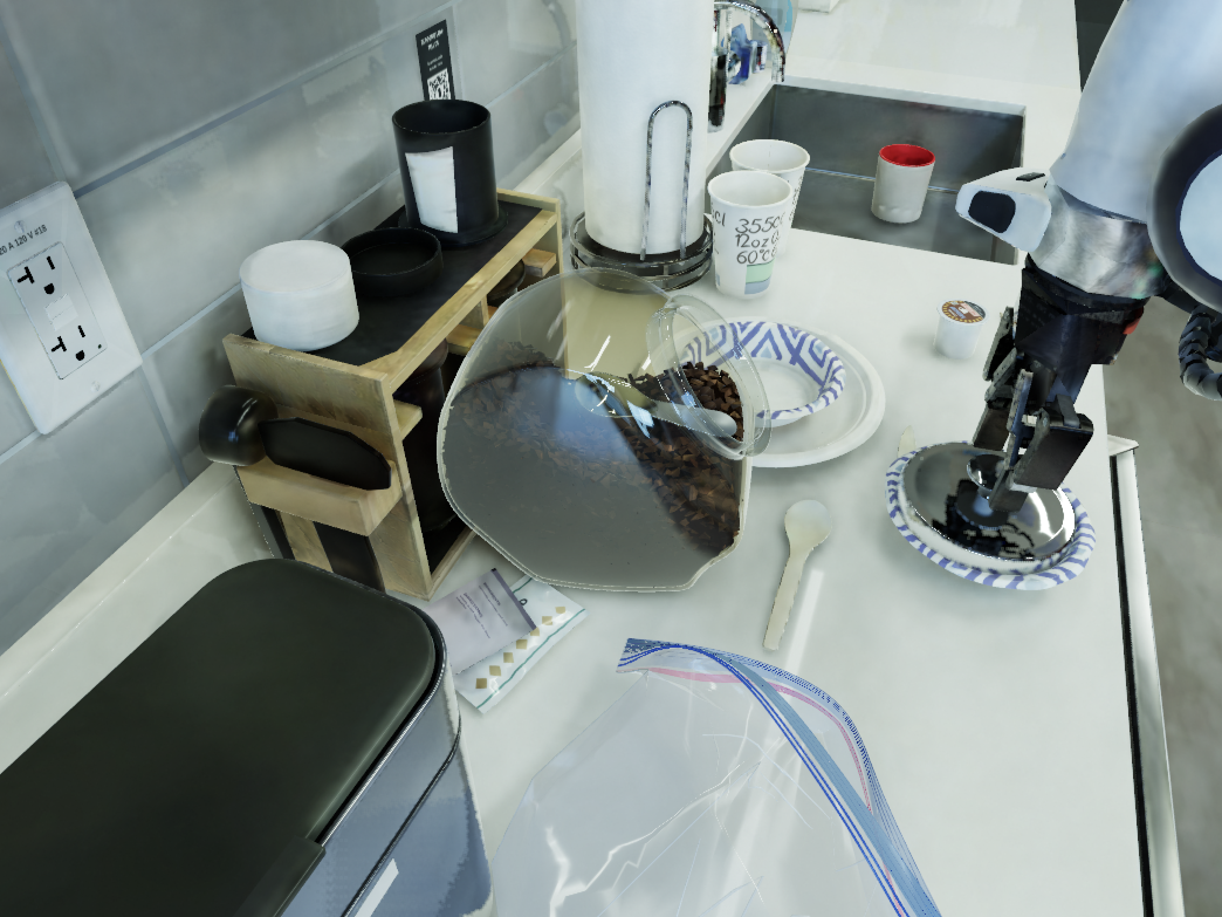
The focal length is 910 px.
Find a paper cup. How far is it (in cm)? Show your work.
Pixel: (741, 253)
Edge pixels: (749, 170), (749, 298)
Apparent size = 298 - 170 = 128 px
Real size ≈ 13.6 cm
Depth = focal length · real size / apparent size = 910 · 13.6 / 128 = 96.7 cm
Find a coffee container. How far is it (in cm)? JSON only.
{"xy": [605, 464], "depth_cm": 57.8}
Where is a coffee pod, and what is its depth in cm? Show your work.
Pixel: (970, 315)
Edge pixels: (959, 359), (964, 298)
Apparent size = √((964 - 959)² + (359 - 298)²) = 61 px
Real size ≈ 6.1 cm
Depth = focal length · real size / apparent size = 910 · 6.1 / 61 = 91.0 cm
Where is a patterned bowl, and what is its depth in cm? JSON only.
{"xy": [1070, 561], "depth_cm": 64.5}
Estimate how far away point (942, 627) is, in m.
0.643
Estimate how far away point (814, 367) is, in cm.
85.1
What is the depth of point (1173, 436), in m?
2.166
